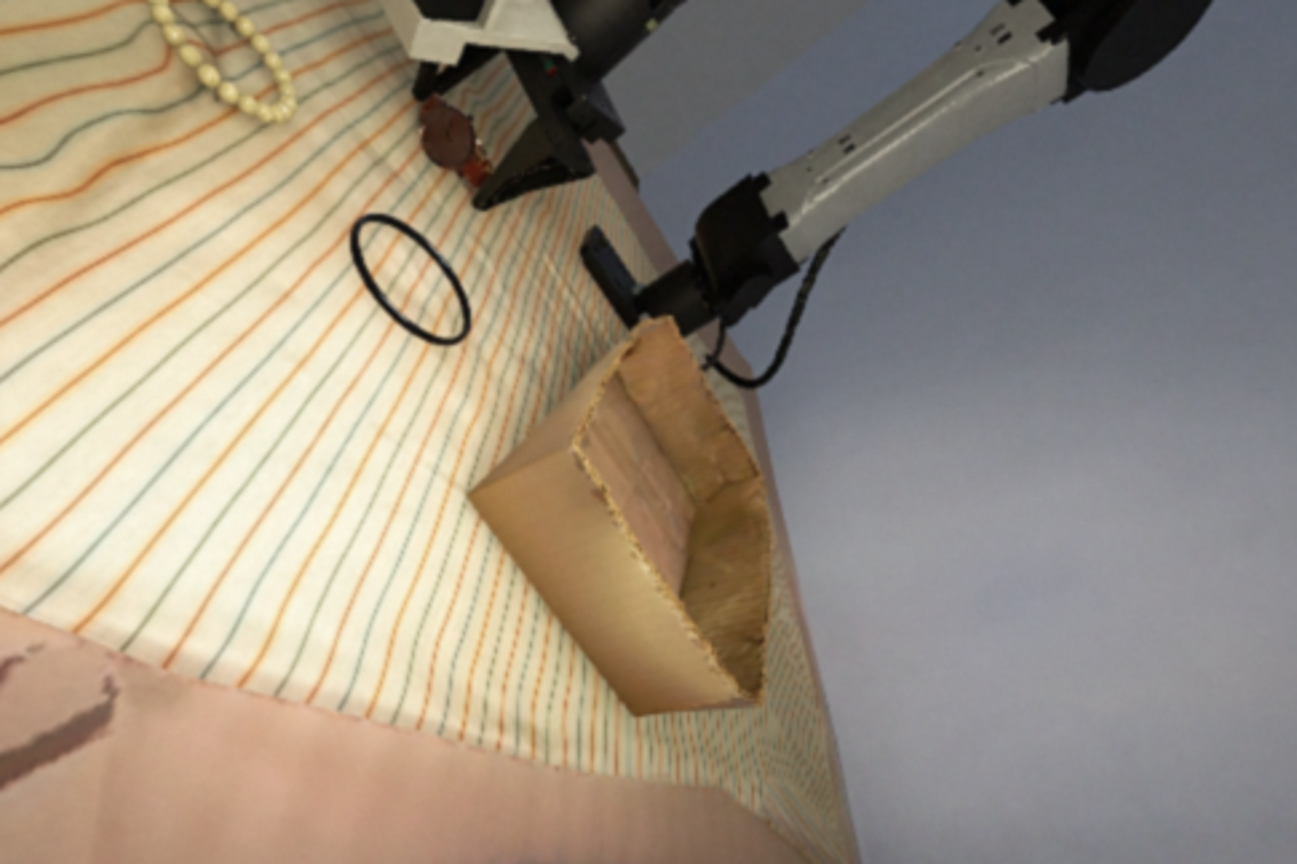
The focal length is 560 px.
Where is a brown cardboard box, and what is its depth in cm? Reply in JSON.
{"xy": [677, 587], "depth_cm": 38.7}
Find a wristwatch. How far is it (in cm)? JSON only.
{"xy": [450, 124], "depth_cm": 33.0}
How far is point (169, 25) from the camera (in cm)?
20.6
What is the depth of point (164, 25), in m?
0.206
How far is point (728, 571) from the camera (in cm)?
38.5
